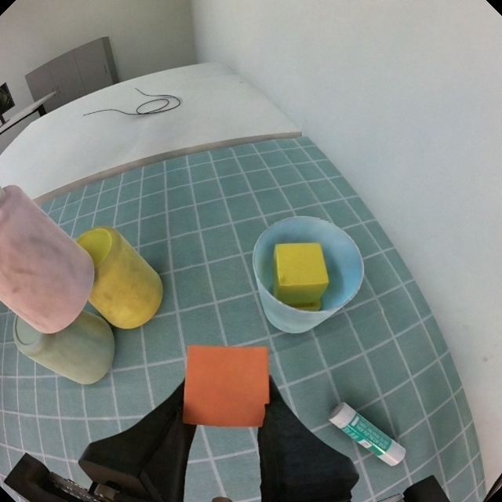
- Teleop check: in the wrist view, should I jog up or down to line up with the yellow cup at 134,298, and how far?
- Around 1.7 centimetres up, I think.
- Distance the end effector must still advance to draw level with the yellow block at 300,282?
- About 5.3 centimetres along the axis.
- Up or down in my own frame, to aim at the yellow block at 300,282?
- Up in the wrist-cam view.
- Relative to the gripper, how far over to the left or right is the yellow cup at 134,298?
- Approximately 9.0 centimetres to the left.
- Operator question: is the yellow block at 300,282 on the right of the gripper? Return a boolean.
- True
- What's the approach distance from the fingertips to the yellow cup at 134,298?
- Approximately 8.1 centimetres.
